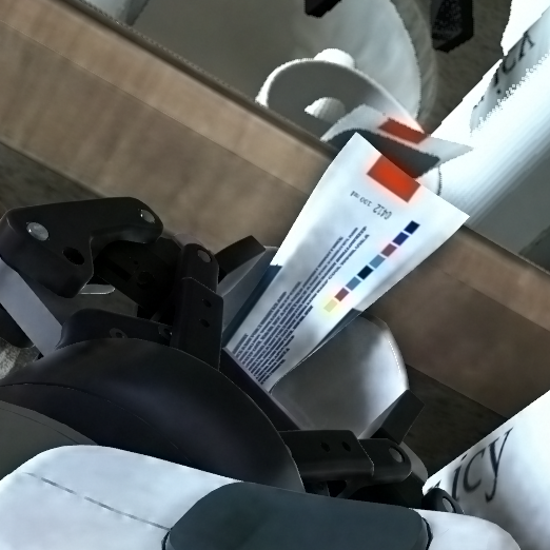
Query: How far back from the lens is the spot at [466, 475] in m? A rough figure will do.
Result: 0.34
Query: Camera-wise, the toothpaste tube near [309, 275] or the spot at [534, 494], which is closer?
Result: spot at [534, 494]
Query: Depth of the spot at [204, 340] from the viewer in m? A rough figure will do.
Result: 0.26
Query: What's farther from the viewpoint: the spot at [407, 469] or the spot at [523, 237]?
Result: spot at [523, 237]
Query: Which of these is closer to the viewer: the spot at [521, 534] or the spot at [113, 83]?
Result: spot at [521, 534]
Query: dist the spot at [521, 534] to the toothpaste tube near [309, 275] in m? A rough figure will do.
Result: 0.13
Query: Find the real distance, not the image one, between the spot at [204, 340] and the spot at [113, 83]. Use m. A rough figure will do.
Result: 0.15
